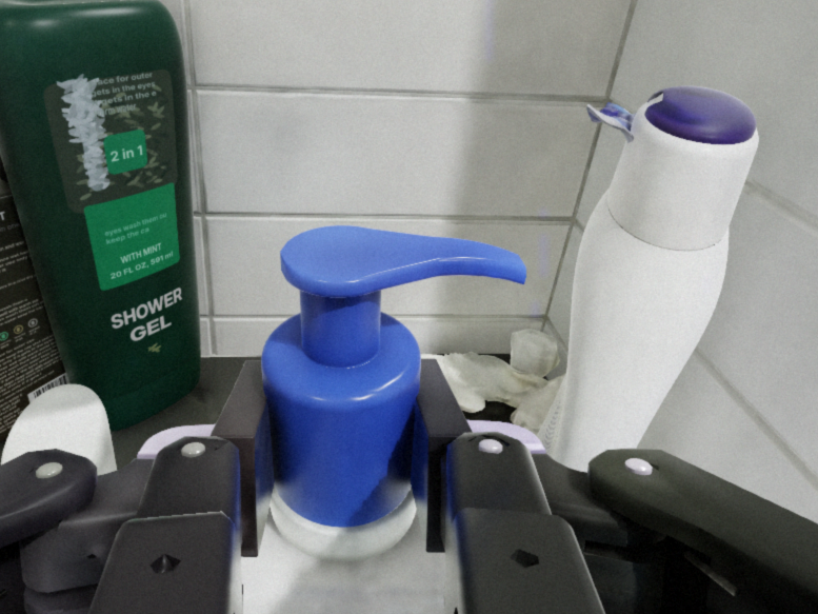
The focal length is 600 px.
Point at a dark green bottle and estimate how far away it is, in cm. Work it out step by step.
Location: (121, 98)
Opposite edges: (16, 206), (191, 171)
Size in pixels = √((191 − 16)² + (206 − 171)²) = 178 px
True size ≈ 8.0 cm
Distance from the camera = focal length × true size ÷ size in pixels = 600 × 8.0 ÷ 178 = 27.0 cm
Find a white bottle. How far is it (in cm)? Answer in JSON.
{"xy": [672, 260], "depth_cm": 15.3}
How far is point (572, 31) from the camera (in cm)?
31.1
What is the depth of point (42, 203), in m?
0.259
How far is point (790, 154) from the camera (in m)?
0.212
